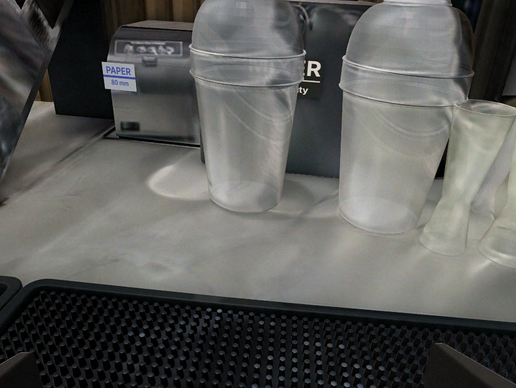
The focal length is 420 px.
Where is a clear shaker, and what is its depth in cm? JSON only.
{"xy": [238, 75], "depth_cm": 30.1}
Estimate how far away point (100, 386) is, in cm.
20.3
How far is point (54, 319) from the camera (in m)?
0.24
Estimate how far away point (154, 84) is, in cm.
48.6
